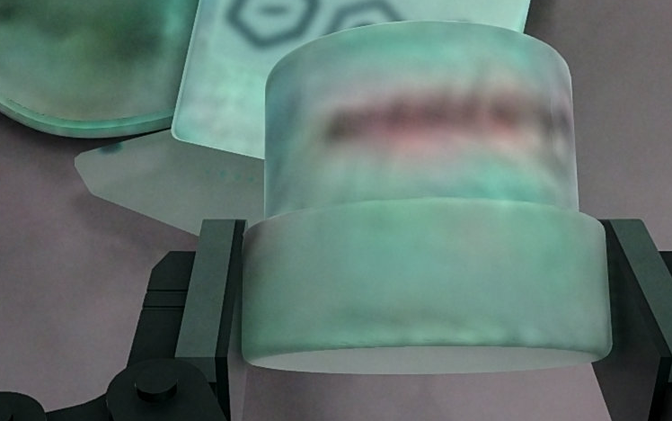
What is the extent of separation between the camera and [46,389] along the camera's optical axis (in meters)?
0.243

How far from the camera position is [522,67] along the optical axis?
14.9 cm

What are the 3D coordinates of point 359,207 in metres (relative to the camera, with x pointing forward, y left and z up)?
(0.139, -0.003, 0.000)

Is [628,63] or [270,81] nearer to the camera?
[270,81]

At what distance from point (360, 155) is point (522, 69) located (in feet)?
0.087

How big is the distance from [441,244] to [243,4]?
102 millimetres

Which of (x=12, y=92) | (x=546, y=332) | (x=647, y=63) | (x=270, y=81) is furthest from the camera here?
(x=647, y=63)

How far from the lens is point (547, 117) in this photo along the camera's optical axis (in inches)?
5.93

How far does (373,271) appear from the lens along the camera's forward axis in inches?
5.37

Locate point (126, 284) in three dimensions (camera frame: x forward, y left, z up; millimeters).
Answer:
(244, 49, -17)

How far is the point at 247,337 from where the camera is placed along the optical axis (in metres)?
0.151

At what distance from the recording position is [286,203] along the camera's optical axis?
0.498ft

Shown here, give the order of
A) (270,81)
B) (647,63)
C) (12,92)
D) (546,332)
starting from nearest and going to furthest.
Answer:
(546,332), (270,81), (12,92), (647,63)

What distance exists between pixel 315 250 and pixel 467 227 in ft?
0.067

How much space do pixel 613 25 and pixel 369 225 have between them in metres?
0.136

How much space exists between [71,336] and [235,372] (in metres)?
0.109

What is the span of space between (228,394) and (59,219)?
0.391ft

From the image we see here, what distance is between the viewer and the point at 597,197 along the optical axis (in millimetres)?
252

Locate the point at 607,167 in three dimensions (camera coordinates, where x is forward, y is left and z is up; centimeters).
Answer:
(25.2, -6.5, 1.0)

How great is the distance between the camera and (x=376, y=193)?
14.2 centimetres

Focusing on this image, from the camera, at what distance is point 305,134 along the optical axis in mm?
150

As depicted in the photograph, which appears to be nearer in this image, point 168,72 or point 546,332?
point 546,332
